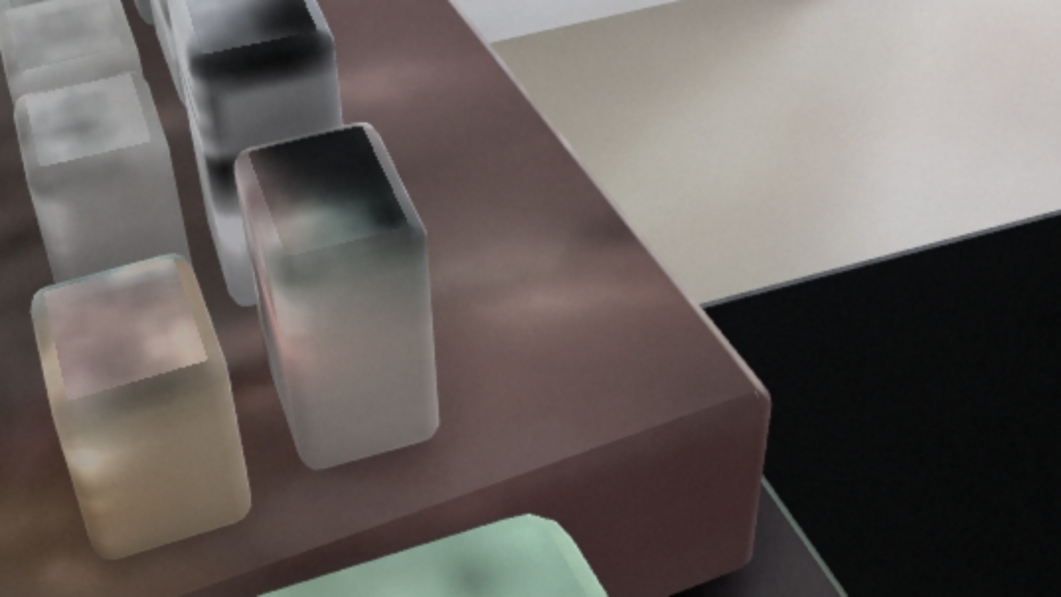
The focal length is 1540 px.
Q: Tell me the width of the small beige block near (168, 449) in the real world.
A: I'd say 20 mm.
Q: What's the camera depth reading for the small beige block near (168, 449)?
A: Roughly 181 mm.
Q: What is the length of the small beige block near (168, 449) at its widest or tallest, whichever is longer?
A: Around 34 mm, longest side.
